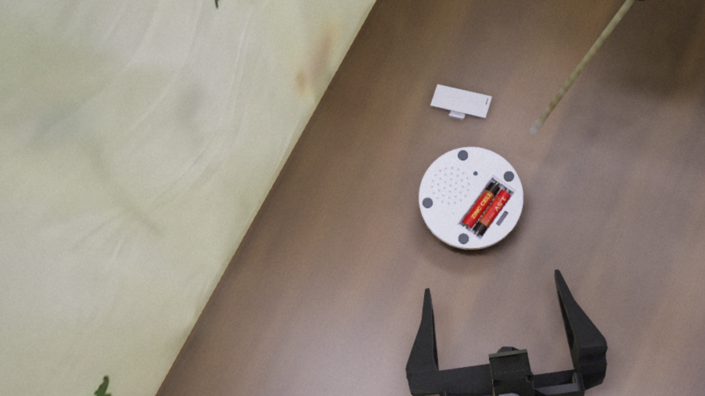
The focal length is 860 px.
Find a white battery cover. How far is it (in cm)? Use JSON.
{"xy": [440, 99], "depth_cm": 80.3}
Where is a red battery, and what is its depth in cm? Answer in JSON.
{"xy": [491, 209], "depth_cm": 72.6}
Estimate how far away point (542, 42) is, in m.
0.815
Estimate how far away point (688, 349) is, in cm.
71.0
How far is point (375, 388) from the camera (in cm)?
72.8
